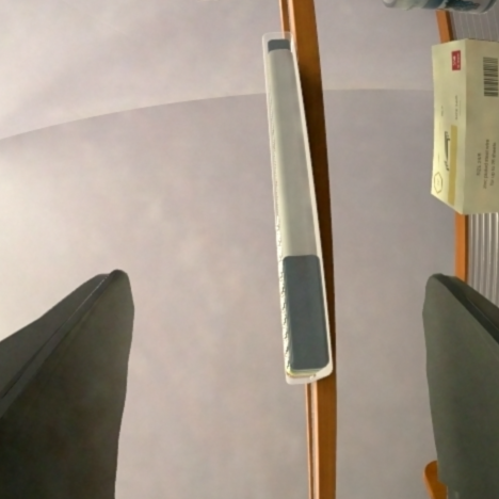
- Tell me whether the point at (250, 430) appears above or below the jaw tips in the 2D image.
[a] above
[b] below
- [b] below
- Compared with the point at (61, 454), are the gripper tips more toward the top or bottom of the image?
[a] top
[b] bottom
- [a] top
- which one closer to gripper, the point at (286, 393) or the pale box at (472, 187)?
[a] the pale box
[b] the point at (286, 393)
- [a] the pale box
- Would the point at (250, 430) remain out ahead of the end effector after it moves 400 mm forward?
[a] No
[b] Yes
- [a] No
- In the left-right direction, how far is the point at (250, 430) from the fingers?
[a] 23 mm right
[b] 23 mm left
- [b] 23 mm left
